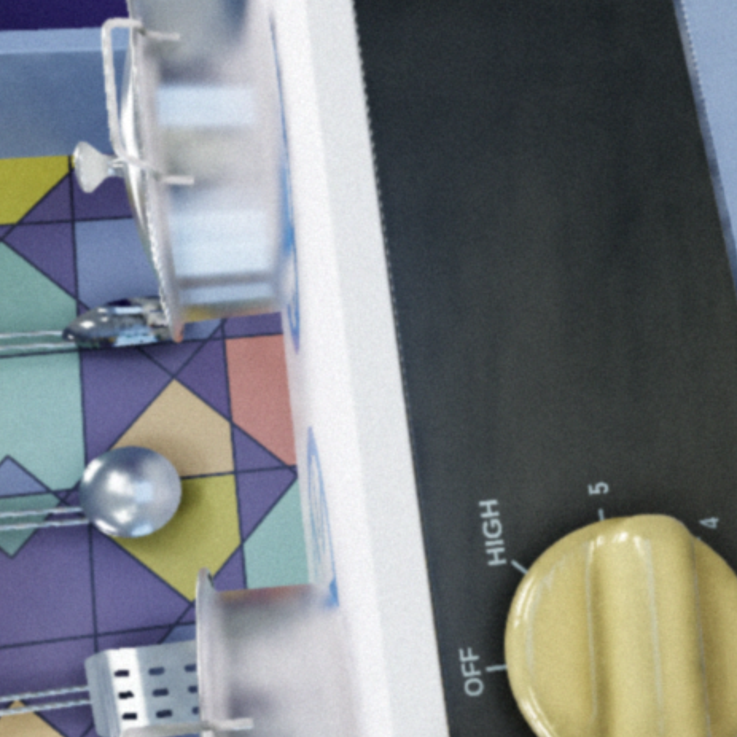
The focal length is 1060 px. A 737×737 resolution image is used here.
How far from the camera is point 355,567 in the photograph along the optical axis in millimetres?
184

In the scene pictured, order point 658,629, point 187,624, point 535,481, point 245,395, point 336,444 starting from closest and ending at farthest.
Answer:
point 658,629
point 535,481
point 336,444
point 187,624
point 245,395

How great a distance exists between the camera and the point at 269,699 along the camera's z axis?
20.6cm

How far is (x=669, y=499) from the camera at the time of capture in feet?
0.55

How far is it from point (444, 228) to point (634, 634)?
7.2 cm

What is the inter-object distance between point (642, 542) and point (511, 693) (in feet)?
0.10

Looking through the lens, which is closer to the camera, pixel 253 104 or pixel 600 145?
pixel 600 145

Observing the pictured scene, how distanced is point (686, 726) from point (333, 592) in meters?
0.12

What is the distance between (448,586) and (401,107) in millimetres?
81

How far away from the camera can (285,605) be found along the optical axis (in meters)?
0.23

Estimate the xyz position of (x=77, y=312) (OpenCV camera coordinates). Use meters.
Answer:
(-0.108, -0.020, 0.401)

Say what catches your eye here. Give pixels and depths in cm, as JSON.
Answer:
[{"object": "silver slotted spatula", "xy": [99, 683], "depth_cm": 35.2}, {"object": "silver pot", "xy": [239, 257], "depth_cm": 27.2}, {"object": "stove knob", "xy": [664, 702], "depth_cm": 13.8}, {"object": "silver ladle", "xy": [134, 473], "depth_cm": 36.8}, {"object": "silver utensil", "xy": [121, 322], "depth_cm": 38.7}]

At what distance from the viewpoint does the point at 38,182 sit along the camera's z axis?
0.41 meters

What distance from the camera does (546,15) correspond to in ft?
0.62

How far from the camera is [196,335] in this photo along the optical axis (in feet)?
1.32

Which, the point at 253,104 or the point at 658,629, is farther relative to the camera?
the point at 253,104

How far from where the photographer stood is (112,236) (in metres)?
0.41

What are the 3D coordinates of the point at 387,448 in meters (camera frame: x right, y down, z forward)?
(0.003, 0.012, 0.164)
